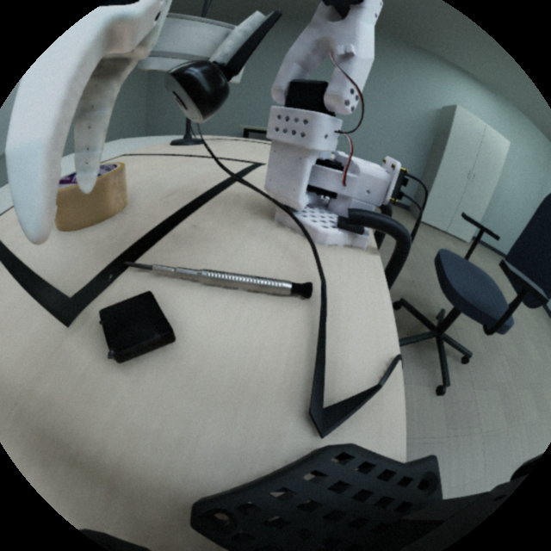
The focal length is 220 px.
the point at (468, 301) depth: 60.2 centimetres
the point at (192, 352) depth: 9.0 centimetres
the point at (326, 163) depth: 17.6 centimetres
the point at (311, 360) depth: 9.6 centimetres
